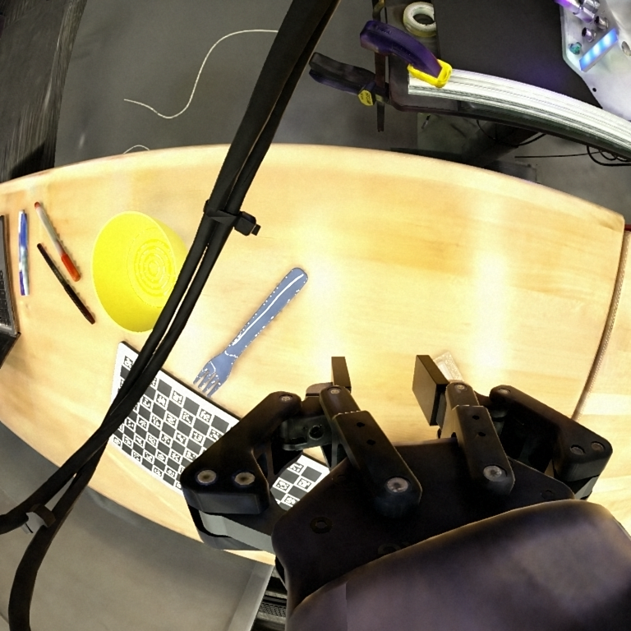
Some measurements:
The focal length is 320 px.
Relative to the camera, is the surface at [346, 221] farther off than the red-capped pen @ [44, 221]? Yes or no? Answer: no
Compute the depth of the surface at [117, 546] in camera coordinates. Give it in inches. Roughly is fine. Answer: 20
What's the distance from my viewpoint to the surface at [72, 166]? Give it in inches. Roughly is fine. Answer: 12
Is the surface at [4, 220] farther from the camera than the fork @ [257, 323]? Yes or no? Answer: yes
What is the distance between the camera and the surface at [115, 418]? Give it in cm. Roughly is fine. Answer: 9
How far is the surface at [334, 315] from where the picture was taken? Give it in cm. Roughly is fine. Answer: 29
